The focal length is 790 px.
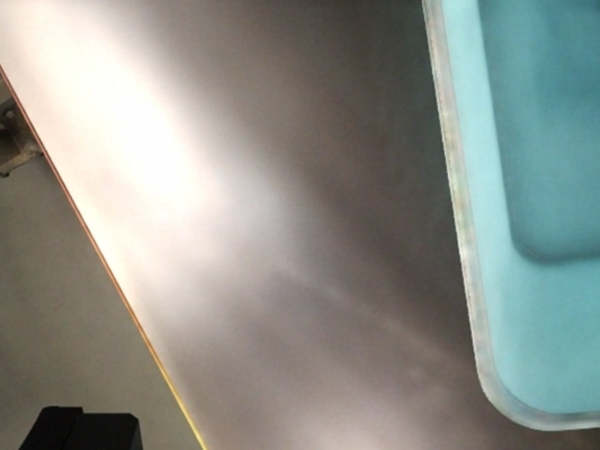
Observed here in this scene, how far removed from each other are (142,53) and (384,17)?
3.31 inches

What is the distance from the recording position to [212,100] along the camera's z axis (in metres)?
0.269

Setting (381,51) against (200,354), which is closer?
(381,51)

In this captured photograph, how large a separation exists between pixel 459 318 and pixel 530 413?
0.351 ft

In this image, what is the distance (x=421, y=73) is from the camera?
25.2cm

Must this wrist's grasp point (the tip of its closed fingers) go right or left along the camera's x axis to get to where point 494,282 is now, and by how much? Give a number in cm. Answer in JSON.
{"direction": "right", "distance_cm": 3.2}

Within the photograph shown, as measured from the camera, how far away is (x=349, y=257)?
0.877 feet

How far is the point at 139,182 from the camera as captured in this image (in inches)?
11.03

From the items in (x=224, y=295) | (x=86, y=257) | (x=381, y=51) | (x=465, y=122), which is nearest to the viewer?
(x=465, y=122)

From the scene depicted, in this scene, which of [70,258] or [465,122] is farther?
[70,258]

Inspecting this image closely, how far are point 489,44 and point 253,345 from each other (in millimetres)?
130

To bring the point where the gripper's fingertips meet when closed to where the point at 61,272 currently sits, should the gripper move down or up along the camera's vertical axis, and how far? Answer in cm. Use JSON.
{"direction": "down", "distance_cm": 4.3}

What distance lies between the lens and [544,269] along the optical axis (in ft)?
0.794

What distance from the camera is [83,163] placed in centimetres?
28.4

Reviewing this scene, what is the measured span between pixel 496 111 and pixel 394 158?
3.6 centimetres

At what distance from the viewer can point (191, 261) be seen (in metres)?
0.281

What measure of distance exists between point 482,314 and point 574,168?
10.6 cm

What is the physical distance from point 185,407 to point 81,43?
13.6 centimetres

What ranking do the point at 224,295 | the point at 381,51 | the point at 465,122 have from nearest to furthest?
the point at 465,122
the point at 381,51
the point at 224,295

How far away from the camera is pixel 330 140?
0.262 meters

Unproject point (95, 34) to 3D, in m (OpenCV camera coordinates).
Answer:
(-0.071, -0.066, 0.274)

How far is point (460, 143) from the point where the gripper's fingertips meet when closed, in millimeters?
59

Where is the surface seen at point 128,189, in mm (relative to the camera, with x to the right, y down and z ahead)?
(-61, -13, 281)

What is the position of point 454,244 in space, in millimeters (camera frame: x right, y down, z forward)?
(51, 6, 258)

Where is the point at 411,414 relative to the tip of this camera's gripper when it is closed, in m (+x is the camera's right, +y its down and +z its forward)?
(0.026, 0.036, 0.154)

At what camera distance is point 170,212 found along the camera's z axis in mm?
279
